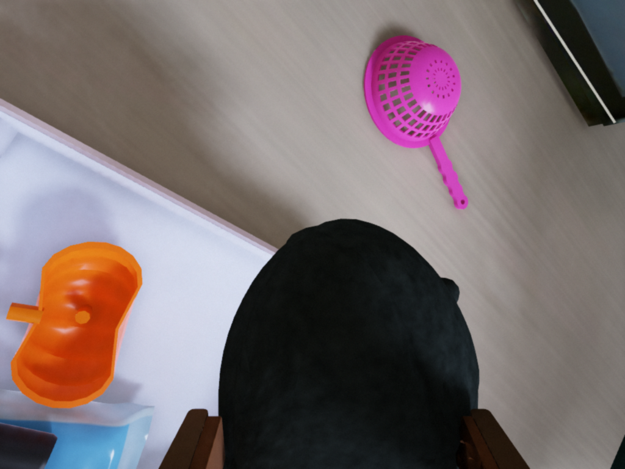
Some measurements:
From the camera's point of view, which is nearer: the pink toy strainer seen at (419, 86) or the orange plastic toy seen at (67, 306)? -> Should be the orange plastic toy.
what is distance of point (53, 261) to the camera
I need it in inches. -> Around 6.2 in.
checking depth order, point (422, 105) or point (14, 368) nearer the camera? -> Point (14, 368) is closer to the camera.
Which is at less depth: point (259, 281) or point (439, 87)? -> Point (259, 281) is the nearer one.
Quick one: point (22, 400) or point (321, 449), which is farther out from the camera? -> I think point (22, 400).
What's the 3D distance the orange plastic toy seen at (67, 306) to the pink toy strainer seen at (419, 86) (inches)? -> Roughly 8.9 in.
